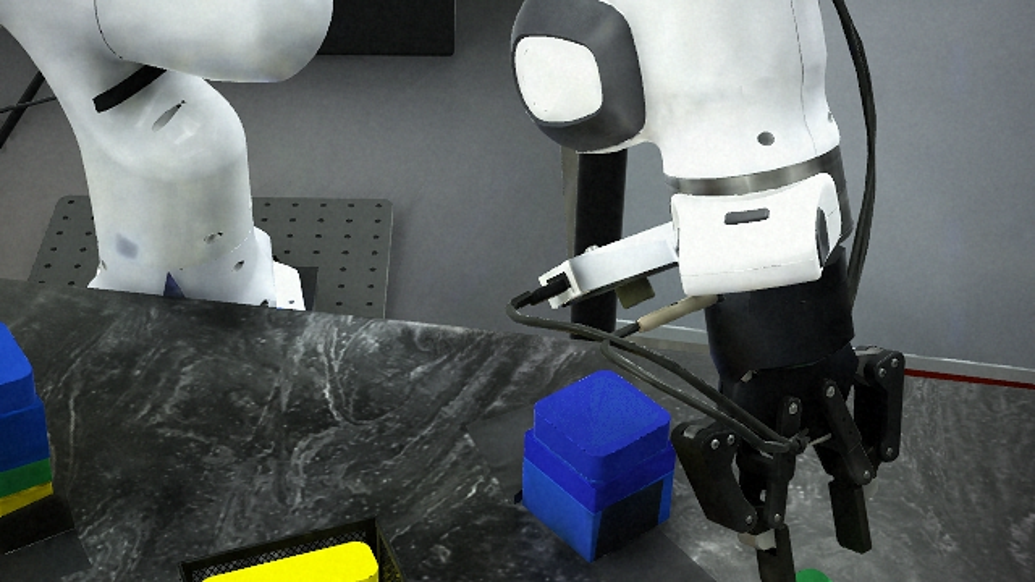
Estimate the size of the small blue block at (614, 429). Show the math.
True span ≈ 7.8 cm
Edge pixels: (542, 471), (659, 405)
Apparent span = √((659 - 542)² + (471 - 405)²) = 134 px
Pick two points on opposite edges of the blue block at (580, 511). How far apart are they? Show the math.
True span ≈ 8.4 cm
Edge pixels: (524, 507), (665, 519)
Apparent span = √((665 - 524)² + (519 - 507)²) = 142 px
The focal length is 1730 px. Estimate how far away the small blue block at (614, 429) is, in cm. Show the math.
Depth = focal length · true span / apparent span = 1730 · 7.8 / 134 = 100.7 cm
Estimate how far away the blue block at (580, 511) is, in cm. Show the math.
Depth = focal length · true span / apparent span = 1730 · 8.4 / 142 = 102.3 cm
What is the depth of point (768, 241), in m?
0.79
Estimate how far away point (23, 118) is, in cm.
171.8
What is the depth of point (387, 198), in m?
1.61
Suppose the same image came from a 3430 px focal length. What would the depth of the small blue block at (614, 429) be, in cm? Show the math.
Depth = focal length · true span / apparent span = 3430 · 7.8 / 134 = 199.7 cm
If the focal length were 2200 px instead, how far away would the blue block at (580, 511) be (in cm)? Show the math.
Depth = focal length · true span / apparent span = 2200 · 8.4 / 142 = 130.1 cm
